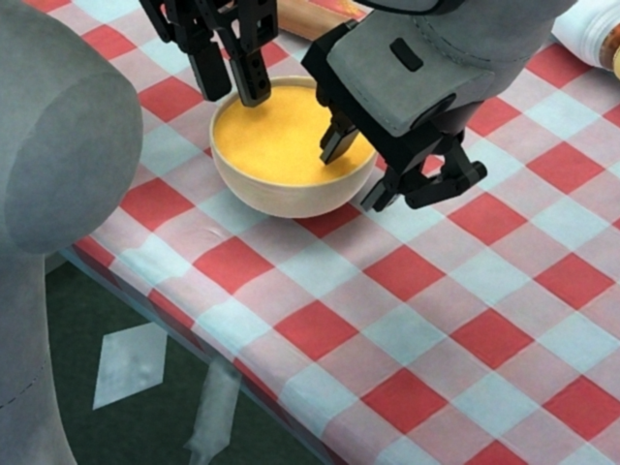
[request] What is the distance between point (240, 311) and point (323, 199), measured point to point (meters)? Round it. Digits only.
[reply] 0.1
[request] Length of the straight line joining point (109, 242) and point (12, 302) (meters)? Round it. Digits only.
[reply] 0.4
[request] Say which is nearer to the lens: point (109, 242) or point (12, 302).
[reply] point (12, 302)
